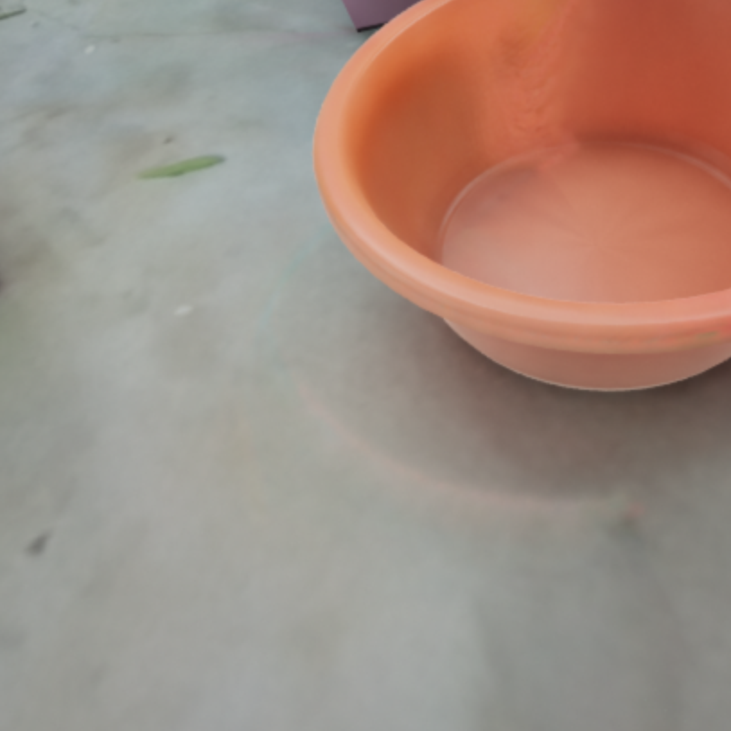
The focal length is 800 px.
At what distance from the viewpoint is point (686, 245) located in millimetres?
442

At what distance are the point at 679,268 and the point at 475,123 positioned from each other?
0.502 ft

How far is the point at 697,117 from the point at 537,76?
0.326 ft

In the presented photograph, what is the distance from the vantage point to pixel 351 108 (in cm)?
40.1

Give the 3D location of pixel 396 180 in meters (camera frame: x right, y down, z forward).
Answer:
(0.018, -0.106, 0.442)

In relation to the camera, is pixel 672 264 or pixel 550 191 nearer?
pixel 672 264

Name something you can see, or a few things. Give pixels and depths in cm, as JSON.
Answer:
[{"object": "orange basin", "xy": [568, 175], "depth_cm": 49.0}]

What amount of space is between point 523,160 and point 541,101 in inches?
1.54

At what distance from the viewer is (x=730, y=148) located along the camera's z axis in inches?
18.03

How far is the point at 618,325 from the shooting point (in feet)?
0.961

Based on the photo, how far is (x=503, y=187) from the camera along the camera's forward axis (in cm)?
49.5

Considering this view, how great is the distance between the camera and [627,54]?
46.5 centimetres

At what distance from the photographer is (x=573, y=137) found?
50.5 cm

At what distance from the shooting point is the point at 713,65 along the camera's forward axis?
441mm

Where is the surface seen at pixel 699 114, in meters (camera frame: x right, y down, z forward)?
(0.203, -0.153, 0.463)

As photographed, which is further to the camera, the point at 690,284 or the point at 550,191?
the point at 550,191

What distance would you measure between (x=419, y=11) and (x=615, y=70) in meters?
0.132
